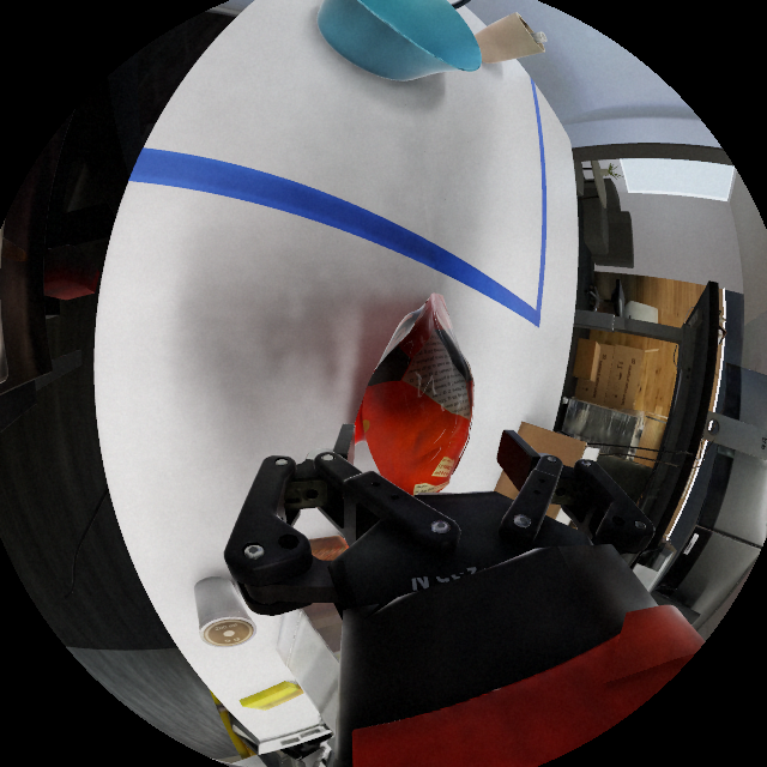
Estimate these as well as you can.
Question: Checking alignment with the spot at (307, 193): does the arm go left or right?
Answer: My answer: left.

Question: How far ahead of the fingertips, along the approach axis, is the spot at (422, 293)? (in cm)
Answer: 9.3 cm along the approach axis.

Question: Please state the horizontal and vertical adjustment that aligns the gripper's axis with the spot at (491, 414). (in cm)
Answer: The gripper should go 12.1 cm to the right and 6.0 cm down.

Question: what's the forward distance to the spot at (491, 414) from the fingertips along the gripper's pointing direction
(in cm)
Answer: 18.1 cm in the pointing direction.

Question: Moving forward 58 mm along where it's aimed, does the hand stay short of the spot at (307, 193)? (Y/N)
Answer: N

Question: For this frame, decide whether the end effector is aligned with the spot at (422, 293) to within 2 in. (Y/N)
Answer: N

